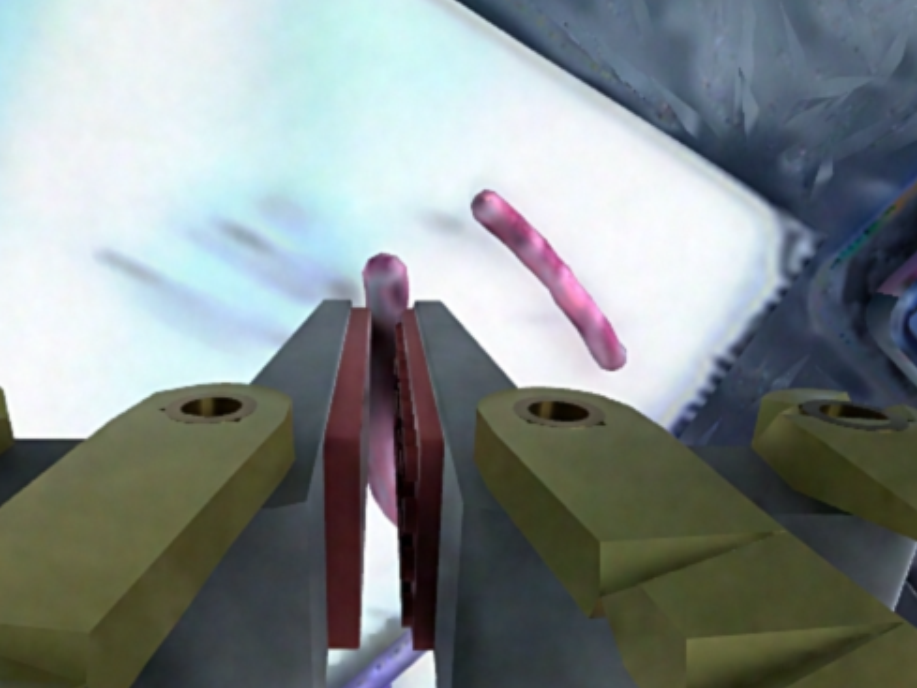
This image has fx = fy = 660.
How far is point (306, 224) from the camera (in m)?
0.13
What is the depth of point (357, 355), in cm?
7.7
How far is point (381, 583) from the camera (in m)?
0.16
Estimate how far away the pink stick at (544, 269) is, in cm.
13.8
